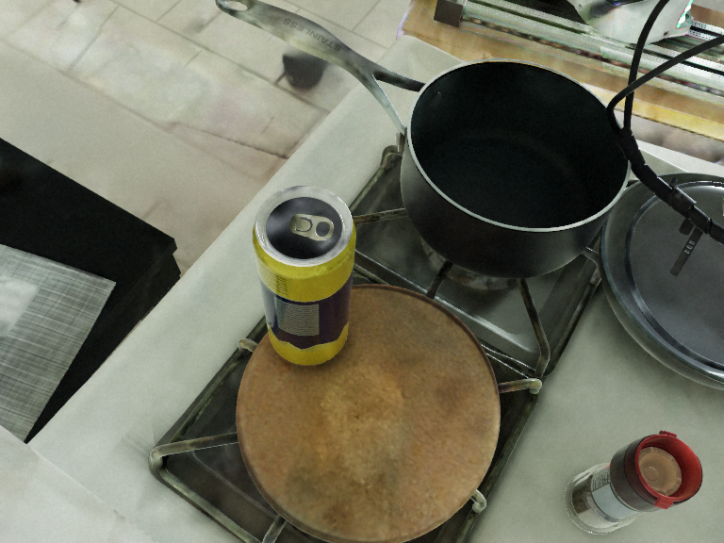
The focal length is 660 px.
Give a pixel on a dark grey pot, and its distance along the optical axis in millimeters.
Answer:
[500,189], 563 millimeters

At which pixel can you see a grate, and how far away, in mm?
(166, 451), 446 mm

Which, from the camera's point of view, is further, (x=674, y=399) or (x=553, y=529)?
(x=674, y=399)

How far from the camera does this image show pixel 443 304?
0.55m

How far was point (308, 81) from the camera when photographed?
1.89 metres

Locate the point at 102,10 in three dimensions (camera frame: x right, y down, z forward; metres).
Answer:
(-0.782, -0.785, 1.981)

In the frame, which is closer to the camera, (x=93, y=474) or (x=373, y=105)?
(x=93, y=474)

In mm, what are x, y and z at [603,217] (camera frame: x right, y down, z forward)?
(173, -39, 470)

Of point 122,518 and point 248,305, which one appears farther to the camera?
point 248,305

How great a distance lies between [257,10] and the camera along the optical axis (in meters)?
0.50

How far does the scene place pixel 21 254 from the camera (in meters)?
0.73

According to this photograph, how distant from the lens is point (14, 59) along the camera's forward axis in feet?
6.12

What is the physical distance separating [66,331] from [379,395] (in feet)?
1.31

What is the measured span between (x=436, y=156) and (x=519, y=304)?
0.15m

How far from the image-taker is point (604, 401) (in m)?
0.52

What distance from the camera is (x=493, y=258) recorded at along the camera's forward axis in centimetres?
48.4

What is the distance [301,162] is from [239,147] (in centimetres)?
121.8

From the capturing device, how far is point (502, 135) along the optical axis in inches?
23.23

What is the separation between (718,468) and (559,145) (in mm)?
287

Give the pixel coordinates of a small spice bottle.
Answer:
(636, 466)
